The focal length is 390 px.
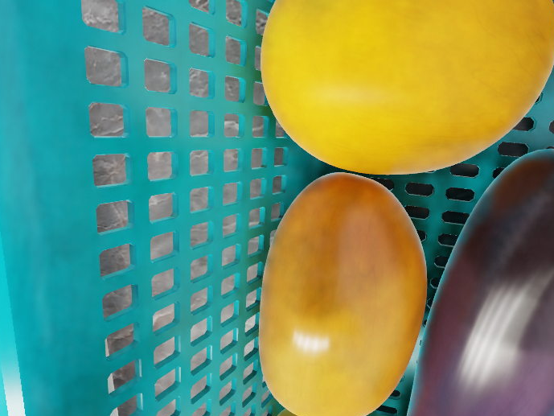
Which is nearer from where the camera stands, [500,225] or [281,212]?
[500,225]

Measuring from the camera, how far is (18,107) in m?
0.074

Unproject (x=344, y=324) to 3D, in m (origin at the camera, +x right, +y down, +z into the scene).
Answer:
(0.021, 0.035, 0.114)

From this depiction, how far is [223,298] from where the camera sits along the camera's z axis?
0.131 m

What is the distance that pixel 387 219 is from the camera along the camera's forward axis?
12.0 cm

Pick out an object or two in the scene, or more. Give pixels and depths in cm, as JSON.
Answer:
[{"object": "orange-brown oval produce", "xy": [352, 306], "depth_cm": 11.4}, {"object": "teal vegetable basket", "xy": [10, 158], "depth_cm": 7.4}, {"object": "dark purple eggplant", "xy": [529, 282], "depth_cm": 9.8}]

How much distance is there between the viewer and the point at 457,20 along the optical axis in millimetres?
85

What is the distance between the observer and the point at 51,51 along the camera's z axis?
0.251 ft

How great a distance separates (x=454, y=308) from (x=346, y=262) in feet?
0.128

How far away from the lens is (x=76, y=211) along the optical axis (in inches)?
3.34

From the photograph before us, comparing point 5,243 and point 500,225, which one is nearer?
point 5,243

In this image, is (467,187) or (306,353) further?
(467,187)

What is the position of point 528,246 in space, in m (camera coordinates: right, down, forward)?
(0.068, 0.010, 0.096)

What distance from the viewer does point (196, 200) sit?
190mm

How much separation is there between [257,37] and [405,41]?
53 millimetres

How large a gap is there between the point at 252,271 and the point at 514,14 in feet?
0.470

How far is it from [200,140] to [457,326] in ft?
0.315

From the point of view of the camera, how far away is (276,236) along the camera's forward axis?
0.134 m
